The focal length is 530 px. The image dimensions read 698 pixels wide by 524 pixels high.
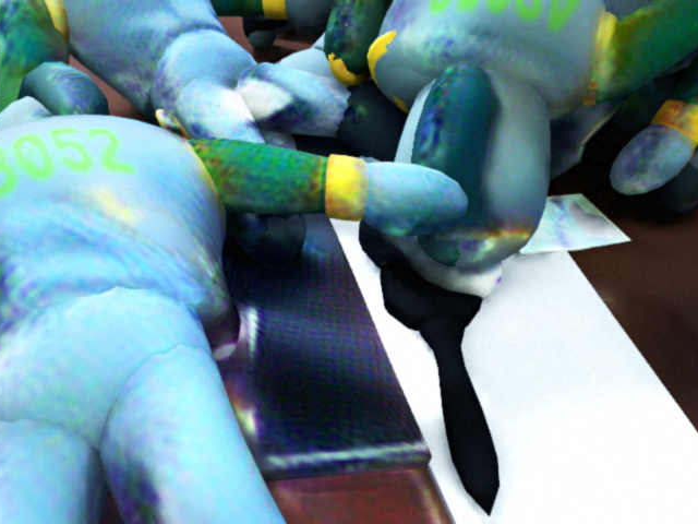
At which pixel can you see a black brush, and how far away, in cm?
(459, 415), 18.8 cm

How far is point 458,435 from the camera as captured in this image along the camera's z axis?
0.184 m

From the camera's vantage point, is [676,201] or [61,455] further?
[676,201]

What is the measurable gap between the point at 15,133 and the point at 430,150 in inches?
5.25

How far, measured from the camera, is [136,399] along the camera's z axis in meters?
0.118

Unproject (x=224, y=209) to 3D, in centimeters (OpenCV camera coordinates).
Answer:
(-4.5, -1.9, 18.9)

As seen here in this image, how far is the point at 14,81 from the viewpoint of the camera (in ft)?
0.834

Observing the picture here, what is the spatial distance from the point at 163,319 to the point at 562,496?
5.66 inches

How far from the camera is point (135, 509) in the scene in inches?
4.28

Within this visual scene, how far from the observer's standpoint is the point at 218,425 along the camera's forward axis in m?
0.123

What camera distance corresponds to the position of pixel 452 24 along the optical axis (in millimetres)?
197

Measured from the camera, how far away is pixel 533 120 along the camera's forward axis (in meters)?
0.198

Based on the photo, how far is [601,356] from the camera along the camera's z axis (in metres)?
0.222

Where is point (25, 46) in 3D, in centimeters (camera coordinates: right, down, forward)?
(-15.8, -10.5, 25.2)

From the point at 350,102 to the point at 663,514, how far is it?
208mm

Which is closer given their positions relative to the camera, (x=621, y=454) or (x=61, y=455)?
(x=61, y=455)

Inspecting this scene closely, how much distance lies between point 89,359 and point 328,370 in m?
0.107
